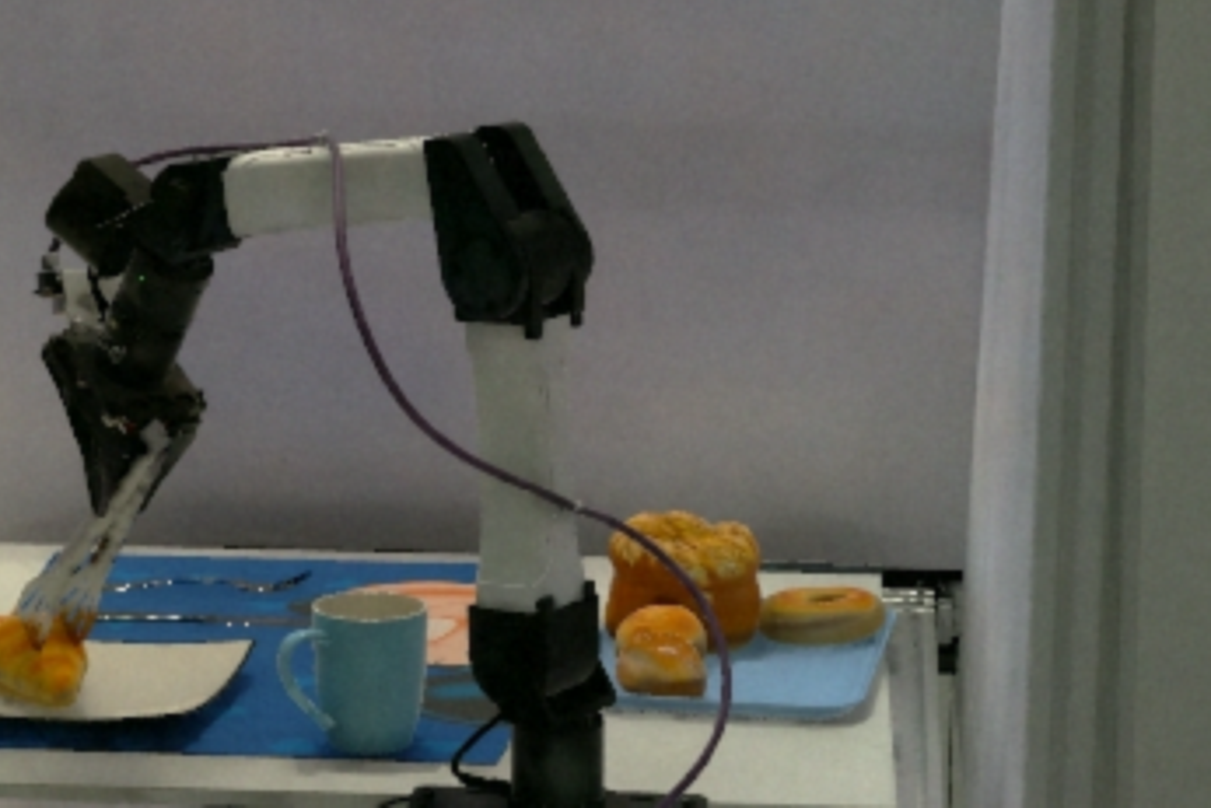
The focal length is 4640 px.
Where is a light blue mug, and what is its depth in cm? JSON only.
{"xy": [372, 676], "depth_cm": 330.6}
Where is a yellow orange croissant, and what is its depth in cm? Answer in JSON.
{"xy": [61, 687], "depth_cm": 340.8}
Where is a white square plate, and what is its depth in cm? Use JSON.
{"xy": [124, 673], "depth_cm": 351.3}
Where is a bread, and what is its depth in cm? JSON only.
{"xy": [813, 624], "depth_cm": 359.8}
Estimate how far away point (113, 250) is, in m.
3.239
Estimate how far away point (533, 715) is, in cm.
306.9
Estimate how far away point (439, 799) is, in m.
3.132
